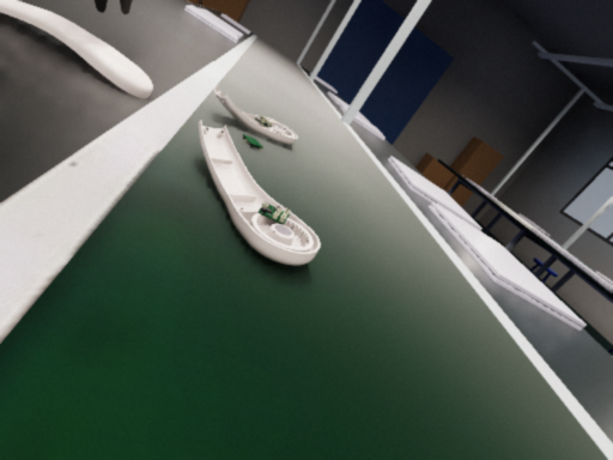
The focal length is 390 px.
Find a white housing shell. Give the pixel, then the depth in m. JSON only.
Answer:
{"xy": [64, 30], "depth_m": 0.384}

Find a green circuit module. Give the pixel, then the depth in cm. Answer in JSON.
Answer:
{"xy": [275, 213], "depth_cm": 30.8}

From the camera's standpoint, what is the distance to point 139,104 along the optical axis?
1.337 ft

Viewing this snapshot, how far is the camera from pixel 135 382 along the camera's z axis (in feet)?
0.502

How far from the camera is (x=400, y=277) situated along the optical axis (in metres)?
0.430

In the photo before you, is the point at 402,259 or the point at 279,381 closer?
the point at 279,381

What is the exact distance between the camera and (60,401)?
0.132 meters

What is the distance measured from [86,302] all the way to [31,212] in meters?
0.062

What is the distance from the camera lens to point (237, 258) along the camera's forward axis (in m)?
0.271

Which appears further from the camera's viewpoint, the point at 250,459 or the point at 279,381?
the point at 279,381

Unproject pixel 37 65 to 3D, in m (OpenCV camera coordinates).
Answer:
(-0.238, -0.146, 0.344)

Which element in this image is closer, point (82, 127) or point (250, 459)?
point (250, 459)

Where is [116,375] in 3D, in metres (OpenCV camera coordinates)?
(-0.074, 0.057, 0.151)

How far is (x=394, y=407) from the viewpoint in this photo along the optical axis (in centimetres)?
23.3

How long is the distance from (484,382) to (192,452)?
0.274 meters

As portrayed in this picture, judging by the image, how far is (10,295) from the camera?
15.2 centimetres

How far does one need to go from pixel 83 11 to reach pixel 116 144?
1.479ft

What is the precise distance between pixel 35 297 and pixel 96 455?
70mm

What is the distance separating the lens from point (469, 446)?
0.801 feet
